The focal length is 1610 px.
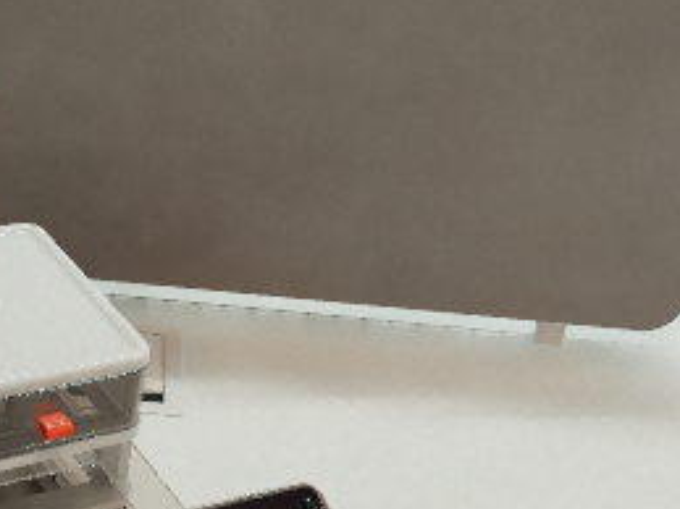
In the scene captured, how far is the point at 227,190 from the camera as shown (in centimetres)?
121.5

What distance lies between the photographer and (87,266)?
123.5cm

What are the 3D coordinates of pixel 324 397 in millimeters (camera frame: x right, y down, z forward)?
(-12, 105, 1191)

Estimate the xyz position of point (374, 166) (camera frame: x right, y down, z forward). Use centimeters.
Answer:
(2.6, -6.6, 121.8)

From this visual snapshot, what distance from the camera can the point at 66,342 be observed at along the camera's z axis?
0.913m

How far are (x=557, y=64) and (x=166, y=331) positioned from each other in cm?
35.6

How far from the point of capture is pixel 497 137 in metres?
1.217

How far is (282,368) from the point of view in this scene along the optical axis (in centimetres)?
121.5

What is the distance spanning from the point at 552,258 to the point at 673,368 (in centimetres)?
14.0

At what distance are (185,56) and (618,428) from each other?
0.424m

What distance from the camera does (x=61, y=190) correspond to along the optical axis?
3.937 feet

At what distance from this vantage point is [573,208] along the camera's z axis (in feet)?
4.115

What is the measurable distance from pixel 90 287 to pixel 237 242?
0.932 feet

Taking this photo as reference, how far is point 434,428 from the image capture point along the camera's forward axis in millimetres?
1180

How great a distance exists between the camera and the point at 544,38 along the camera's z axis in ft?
3.872

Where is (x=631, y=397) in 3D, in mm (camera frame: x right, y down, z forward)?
(223, 109, 1266)

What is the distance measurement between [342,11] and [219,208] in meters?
0.182
